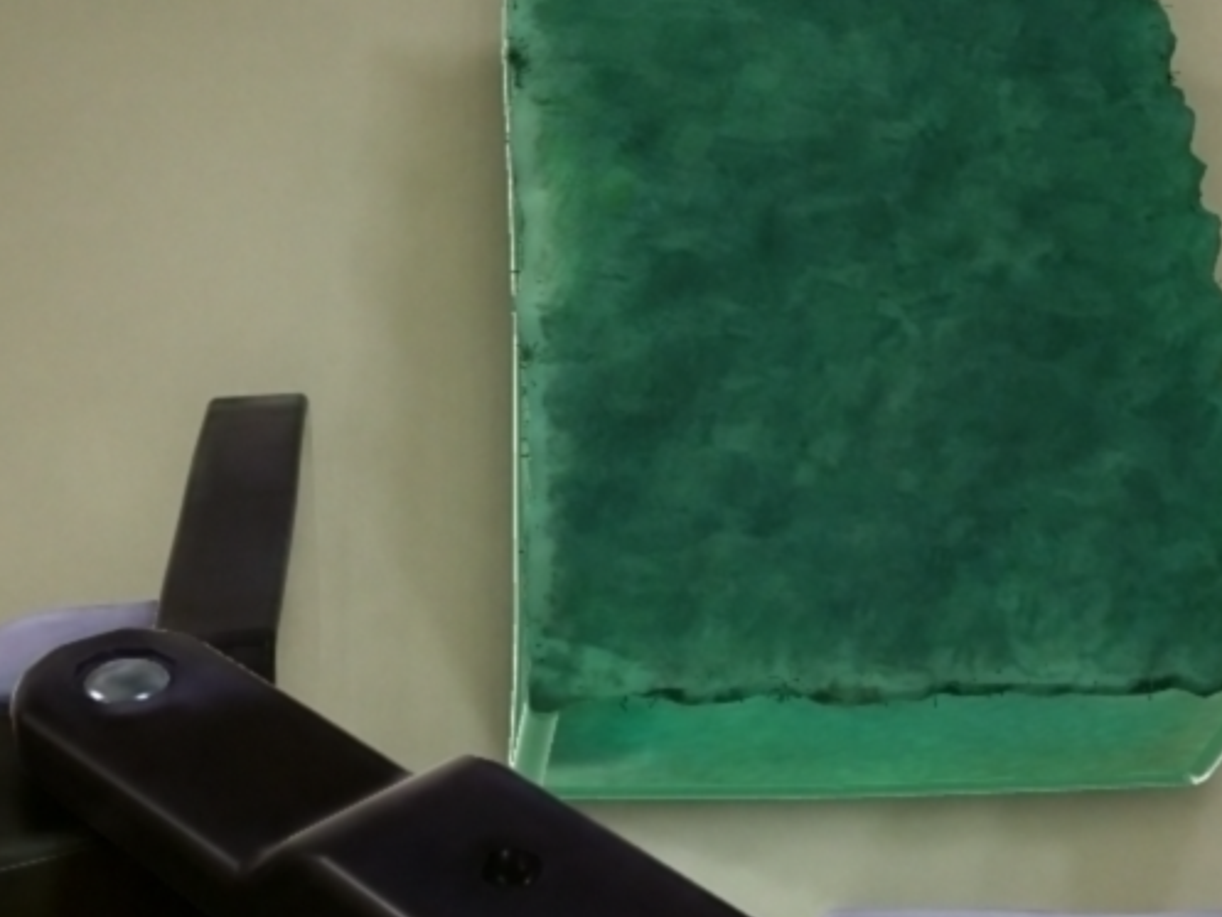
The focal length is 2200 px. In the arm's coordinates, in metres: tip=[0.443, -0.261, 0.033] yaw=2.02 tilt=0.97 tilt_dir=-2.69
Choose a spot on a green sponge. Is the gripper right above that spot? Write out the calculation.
Green sponge: at (775, 244)
Spot straight below the gripper: (852, 475)
Gap right in the picture: about -0.005 m
Gap up in the picture: about 0.022 m
Picture right, in the arm's axes = (cos(yaw), sin(yaw)) = (cos(2.02), sin(2.02)) = (-0.434, 0.901)
Picture up, in the arm's axes = (-sin(yaw), cos(yaw)) = (-0.901, -0.434)
Move = gap right * picture right + gap up * picture up = -0.005 * (-0.434, 0.901) + 0.022 * (-0.901, -0.434) = (-0.018, -0.014) m
New position = tip + move = (0.443, -0.261) + (-0.018, -0.014) = (0.425, -0.275) m
Length of the move = sqrt((-0.018)^2 + (-0.014)^2) = 0.023 m
Lined up (within 0.02 m)? 0.023 >= 0.02, so no
